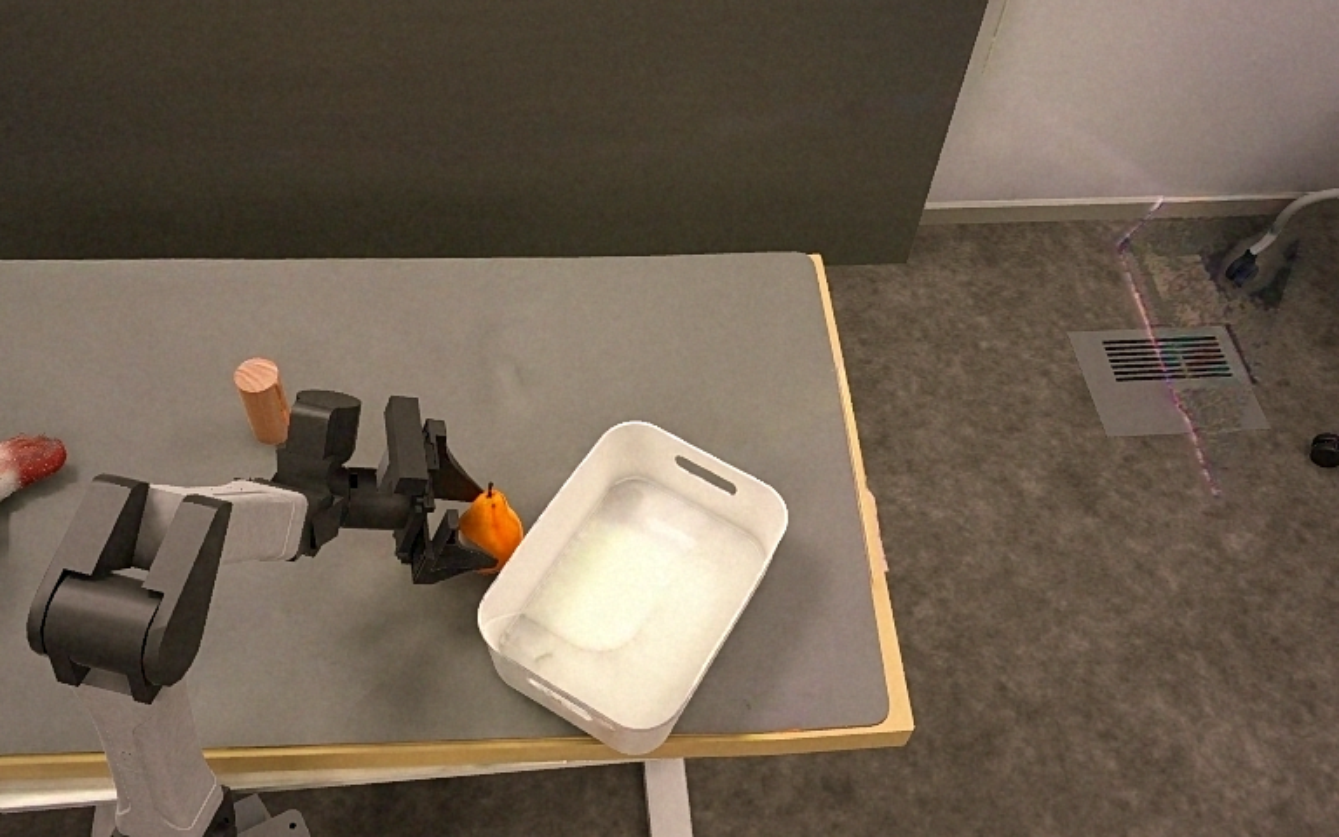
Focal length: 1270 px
please estimate depth for the brown wooden cylinder at x=265, y=414
Round it.
roughly 1.3 m

Before I do anything, I need to know how wide the white plastic basket at x=609, y=651 is. Round it.
roughly 0.2 m

How far into the scene is the white plastic basket at x=609, y=651, counting from the camera? Round it.
roughly 1.2 m

